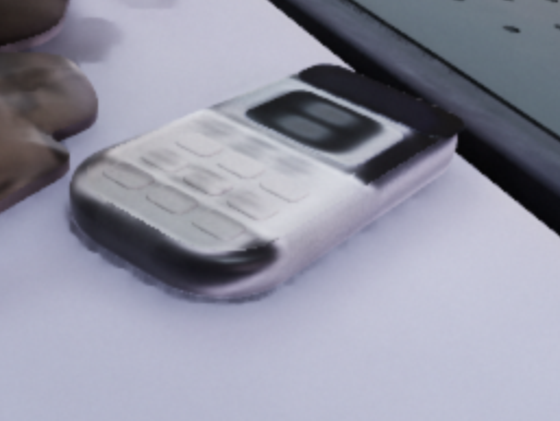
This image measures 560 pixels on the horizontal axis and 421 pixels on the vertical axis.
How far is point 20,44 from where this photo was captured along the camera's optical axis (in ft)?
0.757

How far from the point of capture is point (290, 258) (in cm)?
15.7

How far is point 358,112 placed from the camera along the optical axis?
208 mm

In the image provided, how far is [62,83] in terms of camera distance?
21.1cm

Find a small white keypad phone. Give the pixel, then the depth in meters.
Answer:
(273, 186), 0.171 meters

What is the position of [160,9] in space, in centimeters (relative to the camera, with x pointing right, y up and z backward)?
(-3.6, 6.1, -27.5)

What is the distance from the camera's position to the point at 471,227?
0.190 meters

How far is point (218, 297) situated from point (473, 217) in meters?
0.069

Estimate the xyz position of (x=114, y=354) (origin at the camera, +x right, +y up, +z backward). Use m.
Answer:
(-0.026, -0.023, -0.140)

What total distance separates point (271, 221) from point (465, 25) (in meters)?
0.169

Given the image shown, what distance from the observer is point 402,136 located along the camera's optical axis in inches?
7.87

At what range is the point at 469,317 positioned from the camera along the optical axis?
162 millimetres

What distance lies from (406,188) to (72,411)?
9.0 cm

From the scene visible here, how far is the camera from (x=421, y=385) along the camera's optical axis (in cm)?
14.4
